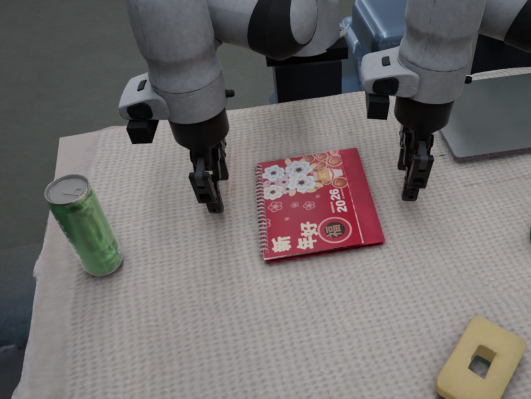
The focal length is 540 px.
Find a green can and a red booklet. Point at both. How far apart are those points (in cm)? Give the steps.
Green can: at (73, 195), depth ≈ 65.6 cm
Red booklet: at (337, 193), depth ≈ 83.3 cm
Gap across the image ≈ 32.2 cm
Depth gap = 83.3 - 65.6 = 17.7 cm
Total distance = sqrt(gap across the image^2 + depth gap^2) = sqrt(32.2^2 + 17.7^2) = 36.7 cm
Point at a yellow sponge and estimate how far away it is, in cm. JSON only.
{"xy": [450, 378], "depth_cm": 60.6}
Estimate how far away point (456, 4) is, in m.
0.576
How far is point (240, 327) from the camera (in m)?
0.692
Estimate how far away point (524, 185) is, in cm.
86.6
